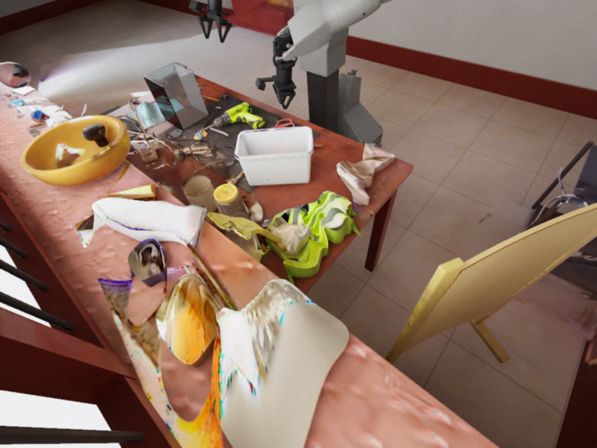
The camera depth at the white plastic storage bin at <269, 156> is thirty-five inches.
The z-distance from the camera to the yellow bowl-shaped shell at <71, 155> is thirty-three inches.
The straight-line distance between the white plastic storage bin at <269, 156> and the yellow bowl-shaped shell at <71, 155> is twenty-three inches.
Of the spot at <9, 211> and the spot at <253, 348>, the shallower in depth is the spot at <253, 348>.
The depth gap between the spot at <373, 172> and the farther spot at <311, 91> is nineteen inches.
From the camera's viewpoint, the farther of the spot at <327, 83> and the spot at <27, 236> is the spot at <327, 83>.
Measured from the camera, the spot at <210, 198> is thirty-six inches away.
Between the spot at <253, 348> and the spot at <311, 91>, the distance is fifty-three inches.
